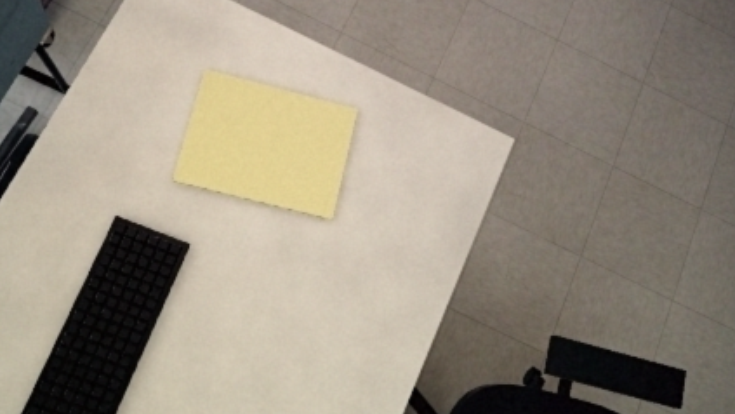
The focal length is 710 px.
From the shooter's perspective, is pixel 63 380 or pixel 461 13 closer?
pixel 63 380

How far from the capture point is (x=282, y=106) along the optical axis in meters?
1.271

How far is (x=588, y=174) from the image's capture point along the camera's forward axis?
2141 mm

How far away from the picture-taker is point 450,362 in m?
1.955

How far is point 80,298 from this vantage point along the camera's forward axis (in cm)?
114.5

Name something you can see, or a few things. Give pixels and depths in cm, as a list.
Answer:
- black keyboard [125,319]: 114.5 cm

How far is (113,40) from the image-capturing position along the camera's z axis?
1.256m

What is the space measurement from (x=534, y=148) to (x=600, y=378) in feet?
3.192

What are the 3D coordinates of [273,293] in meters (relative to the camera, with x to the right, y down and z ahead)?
(-0.158, 0.145, 1.207)

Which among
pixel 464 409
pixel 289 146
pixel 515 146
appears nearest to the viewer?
pixel 289 146

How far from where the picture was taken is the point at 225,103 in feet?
4.120

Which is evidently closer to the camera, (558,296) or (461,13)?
(558,296)

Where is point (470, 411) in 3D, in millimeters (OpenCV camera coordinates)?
(209, 416, 1456)

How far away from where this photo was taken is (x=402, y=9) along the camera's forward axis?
7.088 ft

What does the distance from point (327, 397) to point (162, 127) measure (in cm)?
53.8

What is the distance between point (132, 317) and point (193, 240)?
0.512 ft

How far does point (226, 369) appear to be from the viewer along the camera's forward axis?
116.9 centimetres

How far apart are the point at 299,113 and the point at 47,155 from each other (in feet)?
1.402
